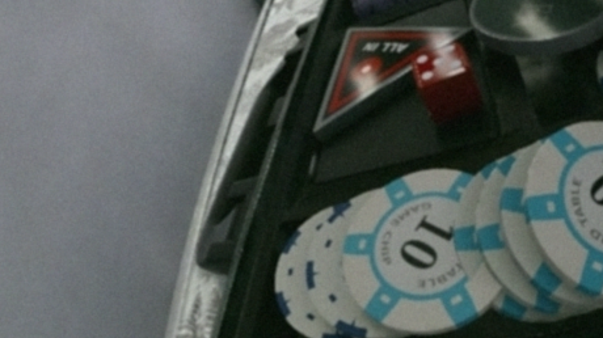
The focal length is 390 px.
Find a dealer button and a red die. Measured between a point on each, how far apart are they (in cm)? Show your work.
Dealer button: pixel (563, 11), depth ≈ 9.7 cm
Red die: pixel (460, 93), depth ≈ 10.6 cm
Offset in the image plane ≈ 4.0 cm
Depth offset = 10.6 - 9.7 = 0.9 cm
Total distance = sqrt(offset in the image plane^2 + depth offset^2) = sqrt(4.0^2 + 0.9^2) = 4.1 cm
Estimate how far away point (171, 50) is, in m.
0.372
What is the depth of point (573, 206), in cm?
6.5
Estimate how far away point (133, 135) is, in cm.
28.4
